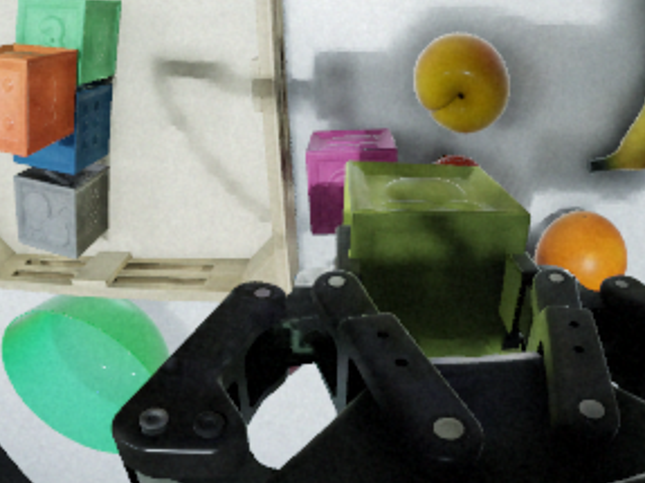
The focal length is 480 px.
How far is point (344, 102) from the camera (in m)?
0.324
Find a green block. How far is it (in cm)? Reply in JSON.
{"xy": [95, 61], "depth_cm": 28.8}
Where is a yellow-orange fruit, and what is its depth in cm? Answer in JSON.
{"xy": [461, 77], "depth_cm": 25.9}
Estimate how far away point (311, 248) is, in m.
0.361
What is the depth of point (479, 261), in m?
0.142
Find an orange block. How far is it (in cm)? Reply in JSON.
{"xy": [25, 102], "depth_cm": 21.7}
